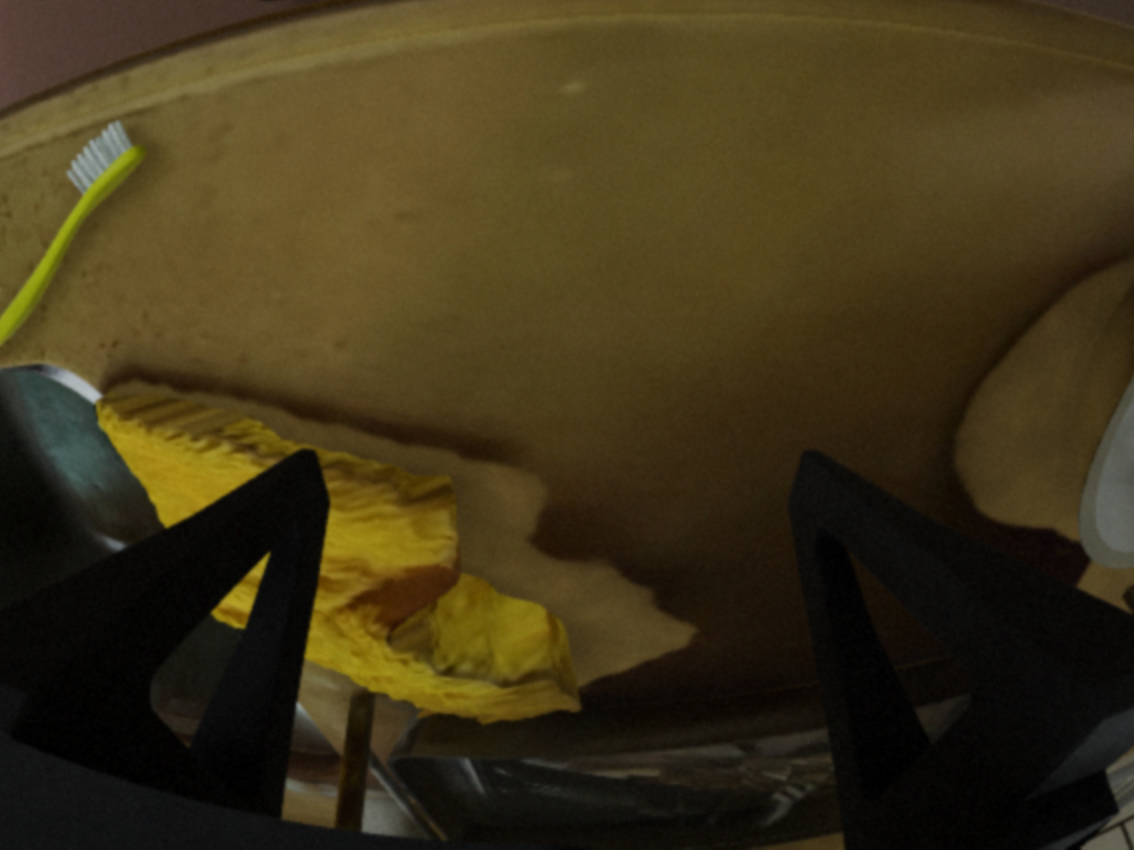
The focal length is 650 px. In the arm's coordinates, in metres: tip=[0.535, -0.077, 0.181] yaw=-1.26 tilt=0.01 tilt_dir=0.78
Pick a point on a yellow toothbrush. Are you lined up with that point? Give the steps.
Yellow toothbrush: at (115, 163)
Going straight down, the gripper lands at: (561, 273)
Offset right in the picture ≈ -0.135 m
Offset up in the picture ≈ 0.047 m
Picture right, in the arm's axes = (cos(yaw), sin(yaw)) = (cos(-1.26), sin(-1.26)) = (0.306, -0.952)
Picture up, in the arm's axes = (-sin(yaw), cos(yaw)) = (0.952, 0.306)
Move = offset right × picture right + offset up × picture up = -0.135 × (0.306, -0.952) + 0.047 × (0.952, 0.306) = (0.003, 0.143) m
Goal = tip + move = (0.535, -0.077) + (0.003, 0.143) = (0.538, 0.066) m
Distance to move = √(0.003² + 0.143²) = 0.143 m
Lined up (within 0.02 m)? 0.143 ≥ 0.02, so no
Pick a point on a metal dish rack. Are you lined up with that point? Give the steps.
Metal dish rack: at (363, 719)
Going straight down, the gripper lands at: (561, 273)
Offset right in the picture ≈ -0.107 m
Offset up in the picture ≈ -0.245 m
Picture right, in the arm's axes = (cos(yaw), sin(yaw)) = (cos(-1.26), sin(-1.26)) = (0.306, -0.952)
Picture up, in the arm's axes = (-sin(yaw), cos(yaw)) = (0.952, 0.306)
Move = offset right × picture right + offset up × picture up = -0.107 × (0.306, -0.952) + (-0.245) × (0.952, 0.306) = (-0.266, 0.027) m
Goal = tip + move = (0.535, -0.077) + (-0.266, 0.027) = (0.269, -0.050) m
Distance to move = √((-0.266)² + 0.027²) = 0.267 m
Lined up (within 0.02 m)? 0.267 ≥ 0.02, so no
